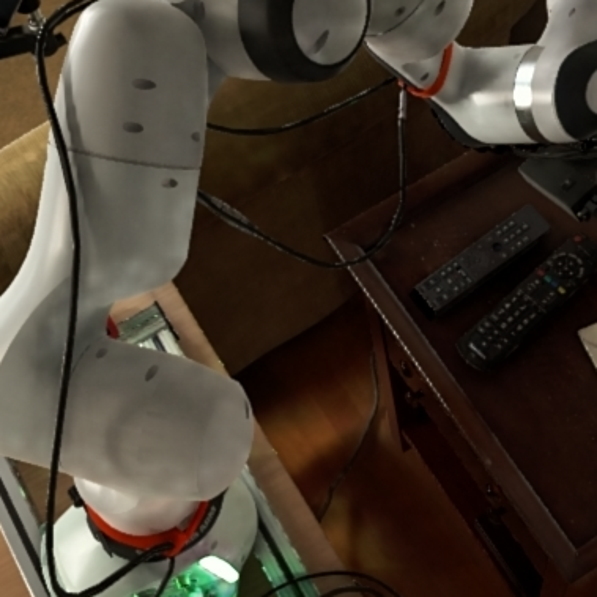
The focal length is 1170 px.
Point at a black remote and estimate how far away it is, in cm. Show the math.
Pixel: (520, 306)
Edge pixels: (467, 362), (595, 242)
Size in the image = √((595 − 467)² + (362 − 242)²) = 175 px
Physical size ≈ 21.1 cm
Distance = focal length × physical size ÷ size in the image = 1170 × 21.1 ÷ 175 = 141.1 cm
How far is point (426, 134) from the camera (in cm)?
179.9
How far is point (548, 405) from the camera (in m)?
1.325
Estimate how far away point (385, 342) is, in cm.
159.2
